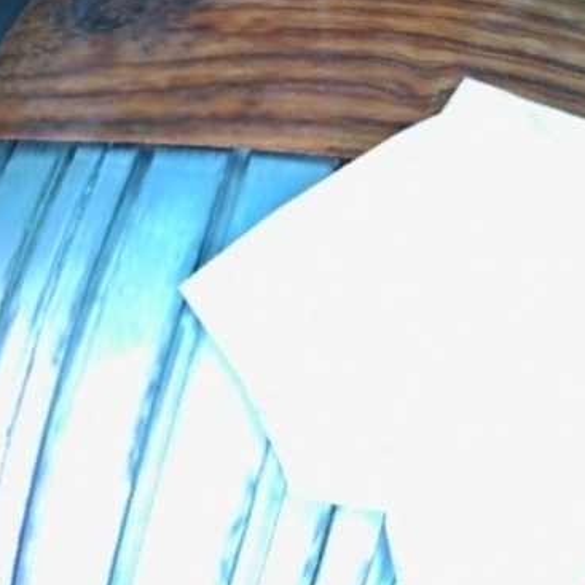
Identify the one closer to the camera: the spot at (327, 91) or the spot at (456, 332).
spot at (456, 332)
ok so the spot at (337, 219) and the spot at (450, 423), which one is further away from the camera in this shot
spot at (337, 219)
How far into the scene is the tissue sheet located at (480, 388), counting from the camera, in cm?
11.9
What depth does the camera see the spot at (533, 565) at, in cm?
11.1
